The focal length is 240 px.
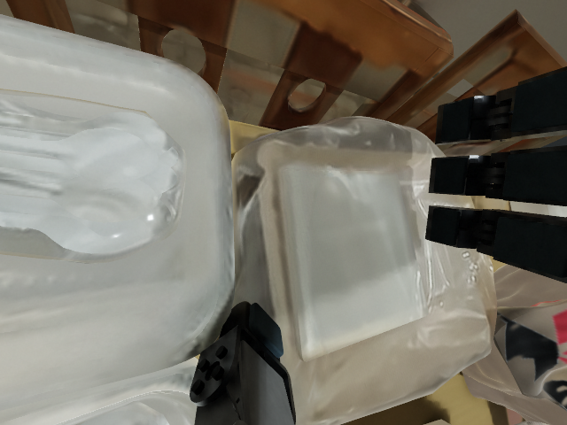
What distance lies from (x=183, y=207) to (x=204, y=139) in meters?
0.043

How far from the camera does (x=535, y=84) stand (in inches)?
4.29

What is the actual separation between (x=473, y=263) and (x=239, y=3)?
0.868 feet

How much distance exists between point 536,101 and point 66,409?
227 millimetres

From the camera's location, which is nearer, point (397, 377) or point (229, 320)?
point (229, 320)

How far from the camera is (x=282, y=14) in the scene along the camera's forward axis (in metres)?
0.151

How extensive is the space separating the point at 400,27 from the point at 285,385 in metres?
0.229

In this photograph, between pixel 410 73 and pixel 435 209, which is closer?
pixel 435 209

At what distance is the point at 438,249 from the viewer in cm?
19.7

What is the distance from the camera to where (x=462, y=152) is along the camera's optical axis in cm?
47.6

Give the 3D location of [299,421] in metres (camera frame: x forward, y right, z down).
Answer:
(0.117, 0.008, 0.104)

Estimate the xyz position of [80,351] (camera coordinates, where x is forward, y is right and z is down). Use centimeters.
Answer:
(10.3, -8.8, 6.0)

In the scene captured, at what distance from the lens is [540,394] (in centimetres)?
21.0

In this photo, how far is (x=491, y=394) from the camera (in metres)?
0.284

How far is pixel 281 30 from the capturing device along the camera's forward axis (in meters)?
0.160

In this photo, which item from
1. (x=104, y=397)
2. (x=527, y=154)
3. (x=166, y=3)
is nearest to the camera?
(x=104, y=397)

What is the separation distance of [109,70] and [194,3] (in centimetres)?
6.7

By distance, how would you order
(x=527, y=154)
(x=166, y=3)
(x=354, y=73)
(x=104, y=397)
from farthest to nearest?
(x=354, y=73), (x=166, y=3), (x=527, y=154), (x=104, y=397)

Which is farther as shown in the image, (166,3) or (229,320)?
(166,3)

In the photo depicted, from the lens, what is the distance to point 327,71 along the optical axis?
0.634 feet

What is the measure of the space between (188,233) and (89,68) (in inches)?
3.75

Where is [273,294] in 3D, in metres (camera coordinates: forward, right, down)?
(0.129, -0.006, 0.045)

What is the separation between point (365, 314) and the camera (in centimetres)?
14.8
